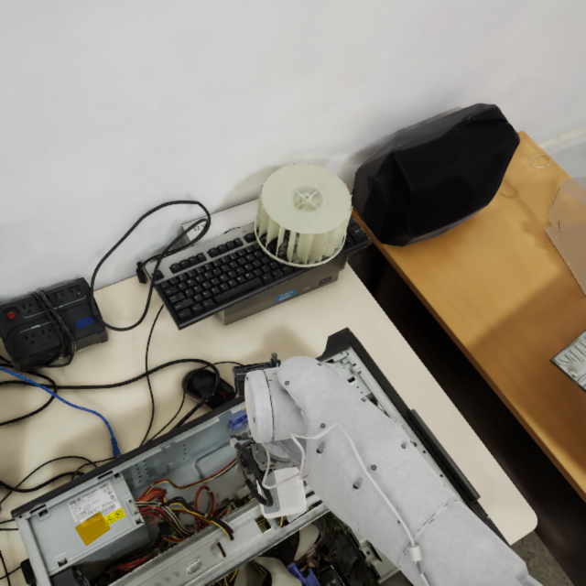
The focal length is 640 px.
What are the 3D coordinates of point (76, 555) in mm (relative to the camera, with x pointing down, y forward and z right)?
(381, 925, -315)

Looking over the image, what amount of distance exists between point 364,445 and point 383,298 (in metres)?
1.292

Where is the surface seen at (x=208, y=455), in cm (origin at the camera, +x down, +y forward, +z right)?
(30.1, 117.9, -15.7)

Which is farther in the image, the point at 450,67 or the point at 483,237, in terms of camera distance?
the point at 483,237

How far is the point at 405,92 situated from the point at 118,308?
78.6 centimetres

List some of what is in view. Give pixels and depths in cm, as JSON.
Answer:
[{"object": "black backpack", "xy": [452, 187], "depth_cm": 137.3}, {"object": "cream fan wheel", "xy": [286, 191], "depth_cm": 126.8}, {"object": "blue network cable", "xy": [117, 453], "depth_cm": 117.4}]

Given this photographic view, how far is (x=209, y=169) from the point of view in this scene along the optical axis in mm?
1279

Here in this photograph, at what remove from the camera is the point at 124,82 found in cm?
102.1

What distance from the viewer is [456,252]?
1.535m

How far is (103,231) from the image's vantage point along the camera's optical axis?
1258 mm

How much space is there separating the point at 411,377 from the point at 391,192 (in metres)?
0.397

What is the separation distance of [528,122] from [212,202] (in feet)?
3.261

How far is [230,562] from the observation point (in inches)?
36.46

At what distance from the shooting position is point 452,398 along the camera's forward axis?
67.63 inches

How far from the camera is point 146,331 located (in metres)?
1.336

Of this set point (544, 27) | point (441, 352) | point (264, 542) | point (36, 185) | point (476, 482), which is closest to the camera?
point (264, 542)

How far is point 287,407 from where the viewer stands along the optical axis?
2.119ft

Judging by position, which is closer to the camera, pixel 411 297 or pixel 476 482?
pixel 476 482
